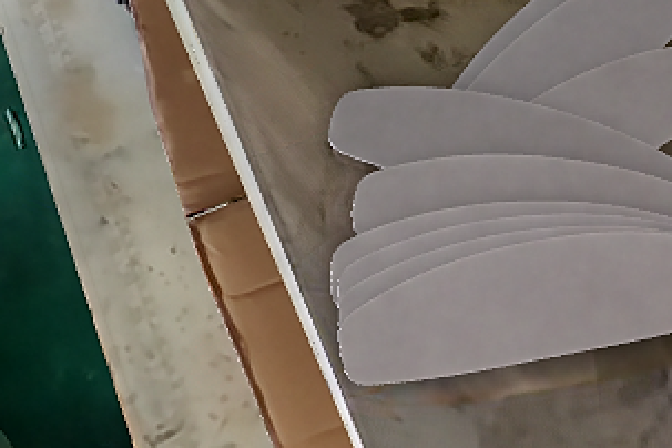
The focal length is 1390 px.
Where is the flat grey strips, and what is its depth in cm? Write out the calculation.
Location: (619, 276)
Edges: (531, 242), (553, 356)
Apparent size = sqrt((553 - 531)^2 + (356 - 242)^2) = 116 px
True size ≈ 4.1 cm
Depth = focal length * true size / apparent size = 1390 * 4.1 / 116 = 49.1 cm
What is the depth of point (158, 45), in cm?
84.9
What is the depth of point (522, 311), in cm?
48.3
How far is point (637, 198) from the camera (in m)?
0.503
